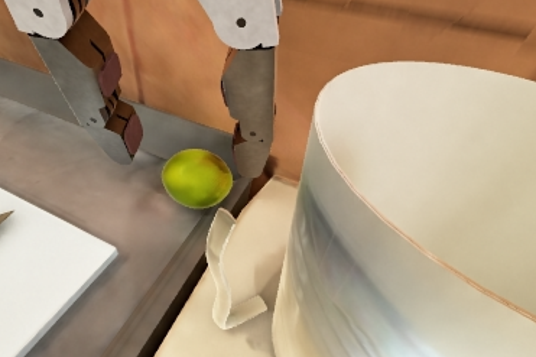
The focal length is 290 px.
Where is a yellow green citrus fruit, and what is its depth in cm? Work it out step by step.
Position in the image: (188, 168)
Edges: (161, 178), (232, 178)
Apparent size = 232 - 161 = 71 px
Real size ≈ 7.0 cm
Depth = focal length · real size / apparent size = 290 · 7.0 / 71 = 28.6 cm
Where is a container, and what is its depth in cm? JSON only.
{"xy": [506, 221], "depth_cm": 14.9}
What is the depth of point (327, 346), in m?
0.116
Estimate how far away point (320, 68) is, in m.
0.243
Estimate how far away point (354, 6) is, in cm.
20.6
